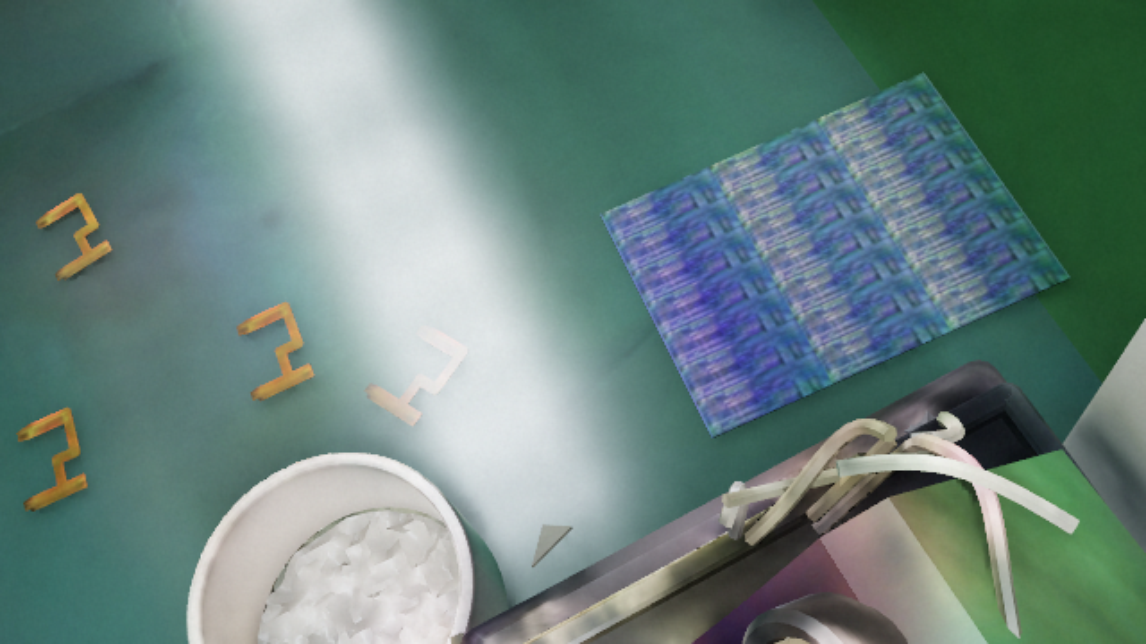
To pick up the blue circuit board, how wide is it across? Round it. Answer in a sentence.
Answer:
That'd be about 0.13 m.
How far away from the viewer does the blue circuit board sit? Round it. Tell me briefly.
Answer:
Somewhere near 0.41 m.
From the camera, how far is the yellow component at (67,417)? Round it. Tell me briefly.
Answer:
About 0.43 m from the camera.
